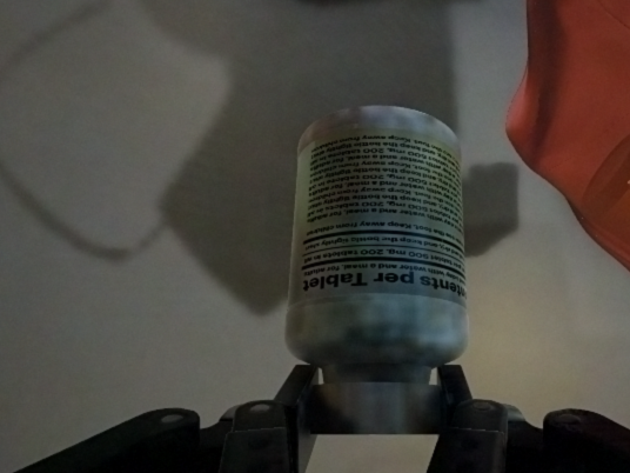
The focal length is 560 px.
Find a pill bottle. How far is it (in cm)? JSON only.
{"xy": [359, 271], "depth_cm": 15.1}
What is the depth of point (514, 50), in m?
0.286
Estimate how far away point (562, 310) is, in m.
0.286
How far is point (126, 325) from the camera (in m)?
0.305
